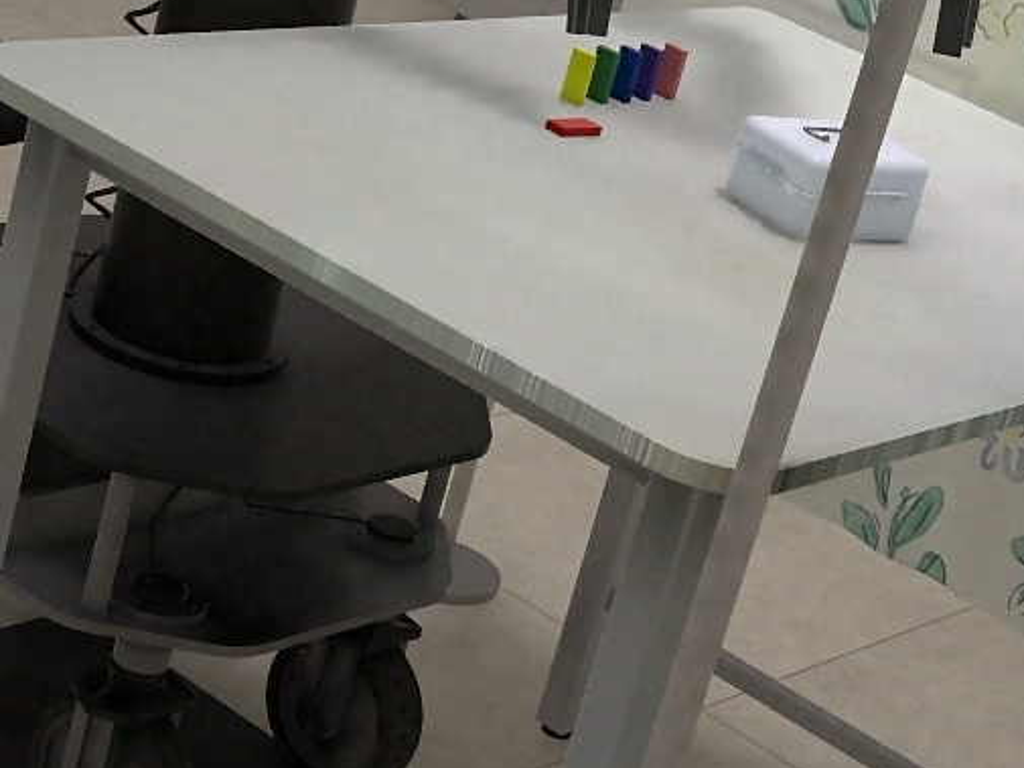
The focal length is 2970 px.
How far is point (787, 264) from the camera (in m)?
2.068
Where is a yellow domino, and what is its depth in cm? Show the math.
Position in the image: (580, 75)
Endpoints: (570, 103), (585, 50)
Span in the image = √((585 - 570)² + (103 - 50)²) = 55 px
Actual span ≈ 4.2 cm
Depth = focal length · actual span / span in the image = 2970 · 4.2 / 55 = 226.8 cm
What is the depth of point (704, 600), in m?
1.592
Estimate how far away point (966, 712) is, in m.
3.248
